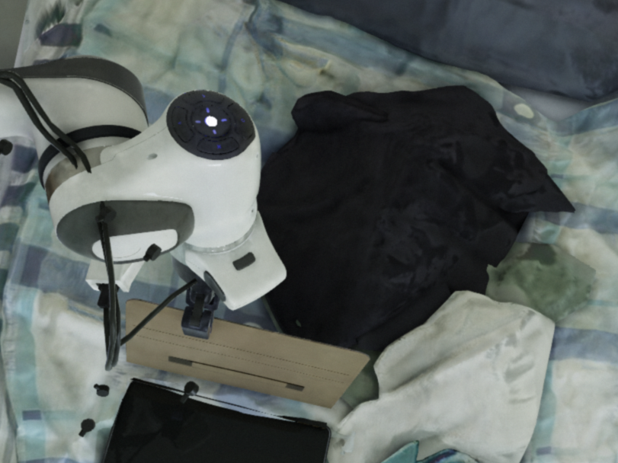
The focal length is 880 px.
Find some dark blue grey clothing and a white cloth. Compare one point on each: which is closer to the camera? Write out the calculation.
Dark blue grey clothing: at (605, 2), depth: about 138.3 cm
White cloth: at (459, 394), depth: about 116.5 cm
Depths: 116.5 < 138.3
Closer: white cloth
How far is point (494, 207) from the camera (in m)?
1.287
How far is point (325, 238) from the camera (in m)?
1.199
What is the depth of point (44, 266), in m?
1.176
